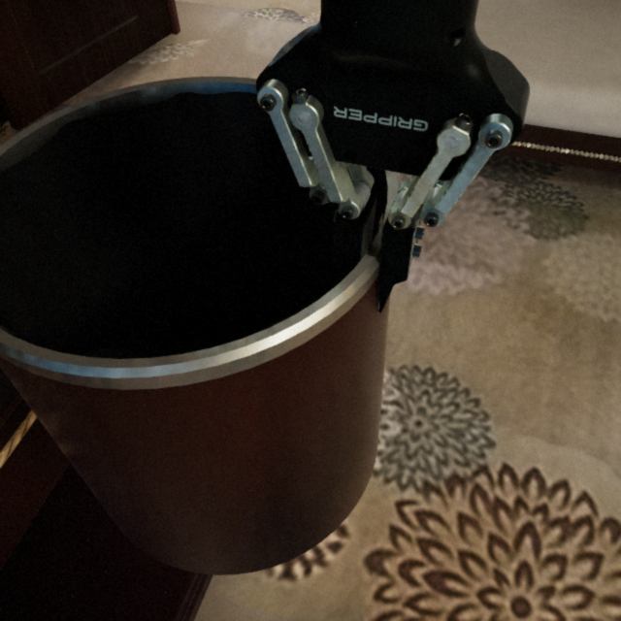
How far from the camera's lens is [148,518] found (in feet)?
1.12

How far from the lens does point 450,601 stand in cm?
113.9

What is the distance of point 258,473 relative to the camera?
0.30m

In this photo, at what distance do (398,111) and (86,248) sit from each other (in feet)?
0.88

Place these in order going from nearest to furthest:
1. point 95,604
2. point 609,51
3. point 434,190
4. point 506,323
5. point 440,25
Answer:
point 440,25, point 434,190, point 95,604, point 506,323, point 609,51

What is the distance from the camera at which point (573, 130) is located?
1.63m

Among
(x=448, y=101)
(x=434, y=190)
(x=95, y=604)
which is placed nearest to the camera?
(x=448, y=101)

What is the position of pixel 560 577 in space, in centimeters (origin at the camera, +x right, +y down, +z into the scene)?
(48.4, 51.8, 116.1)

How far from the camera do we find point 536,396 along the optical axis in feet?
4.67

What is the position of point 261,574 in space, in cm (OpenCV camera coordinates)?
(-9.6, 52.0, 117.8)

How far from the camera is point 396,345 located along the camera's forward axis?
1531 mm

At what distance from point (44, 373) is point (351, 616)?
106.3cm

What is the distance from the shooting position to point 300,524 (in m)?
0.37

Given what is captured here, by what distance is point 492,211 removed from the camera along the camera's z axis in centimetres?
185.7

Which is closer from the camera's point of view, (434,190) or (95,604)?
(434,190)

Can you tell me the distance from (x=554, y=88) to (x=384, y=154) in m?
1.59

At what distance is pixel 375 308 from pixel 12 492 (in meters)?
0.43

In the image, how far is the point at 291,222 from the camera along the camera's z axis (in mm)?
415

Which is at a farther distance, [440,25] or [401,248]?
[401,248]

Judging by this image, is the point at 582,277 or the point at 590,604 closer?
the point at 590,604

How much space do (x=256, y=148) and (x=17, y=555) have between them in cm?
106.4

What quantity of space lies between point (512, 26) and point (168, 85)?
1735 mm

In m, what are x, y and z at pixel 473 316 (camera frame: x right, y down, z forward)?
(0.431, 0.017, 1.587)
